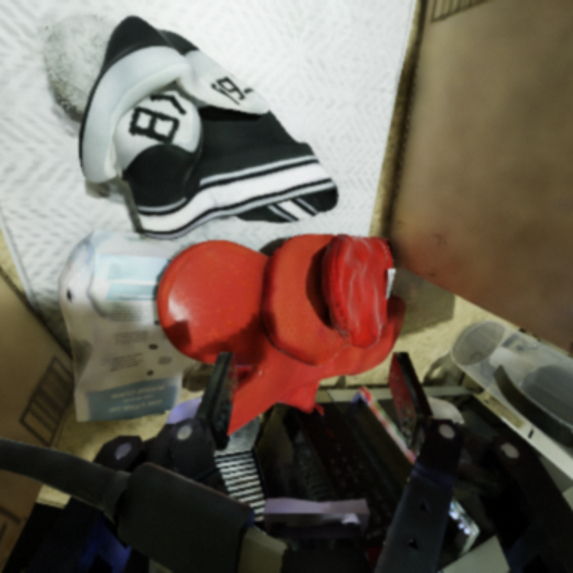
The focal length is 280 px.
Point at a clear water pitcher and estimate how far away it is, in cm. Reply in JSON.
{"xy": [566, 412], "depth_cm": 43.4}
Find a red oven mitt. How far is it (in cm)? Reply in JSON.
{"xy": [345, 296], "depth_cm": 26.0}
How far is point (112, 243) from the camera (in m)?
0.24
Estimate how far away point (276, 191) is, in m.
0.26
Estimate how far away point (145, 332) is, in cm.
26.3
